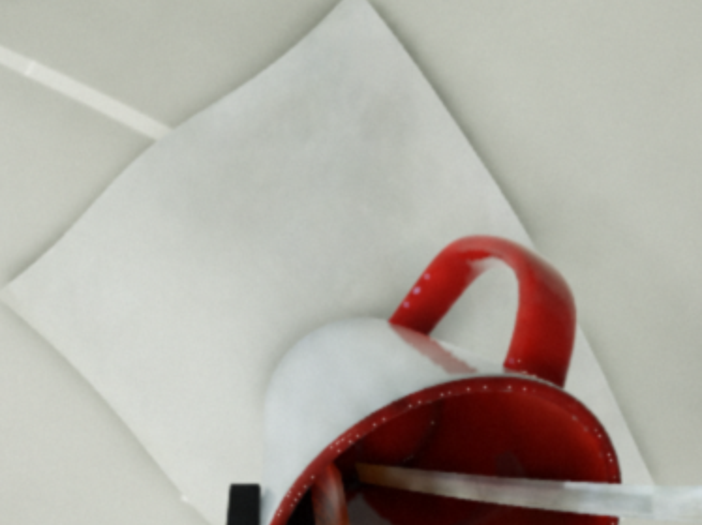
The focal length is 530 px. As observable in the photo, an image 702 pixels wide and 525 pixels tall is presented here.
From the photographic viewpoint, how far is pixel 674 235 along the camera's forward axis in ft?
0.788

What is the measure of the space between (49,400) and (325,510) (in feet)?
0.423

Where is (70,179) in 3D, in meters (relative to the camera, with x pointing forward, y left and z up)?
(0.186, 0.108, 0.035)

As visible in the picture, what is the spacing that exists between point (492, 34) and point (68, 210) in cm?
18.9

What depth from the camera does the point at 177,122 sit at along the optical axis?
0.631ft

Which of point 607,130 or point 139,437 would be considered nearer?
point 139,437

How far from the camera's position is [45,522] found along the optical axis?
0.645 feet

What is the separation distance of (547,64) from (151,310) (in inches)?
7.78

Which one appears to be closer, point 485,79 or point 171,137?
point 171,137

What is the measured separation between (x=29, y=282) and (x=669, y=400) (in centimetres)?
31.5

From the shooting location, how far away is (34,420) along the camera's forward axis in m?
0.192

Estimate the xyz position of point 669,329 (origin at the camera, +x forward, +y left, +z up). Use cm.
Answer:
(24.5, -16.8, -2.9)

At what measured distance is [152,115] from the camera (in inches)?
7.49

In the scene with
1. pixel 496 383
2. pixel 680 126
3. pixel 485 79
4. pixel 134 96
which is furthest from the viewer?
pixel 680 126

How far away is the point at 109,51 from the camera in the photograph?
184 mm

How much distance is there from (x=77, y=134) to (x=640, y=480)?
1.027 ft

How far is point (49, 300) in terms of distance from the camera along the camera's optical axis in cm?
18.2

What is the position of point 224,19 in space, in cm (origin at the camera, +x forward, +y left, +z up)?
(19.1, 4.6, 9.7)

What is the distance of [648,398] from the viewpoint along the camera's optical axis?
0.248 m

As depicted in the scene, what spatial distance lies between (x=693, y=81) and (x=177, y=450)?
0.310 metres

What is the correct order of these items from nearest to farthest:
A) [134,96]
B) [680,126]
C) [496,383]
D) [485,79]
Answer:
[496,383]
[134,96]
[485,79]
[680,126]

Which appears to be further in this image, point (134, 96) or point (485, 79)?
point (485, 79)

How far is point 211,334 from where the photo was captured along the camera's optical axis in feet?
0.653
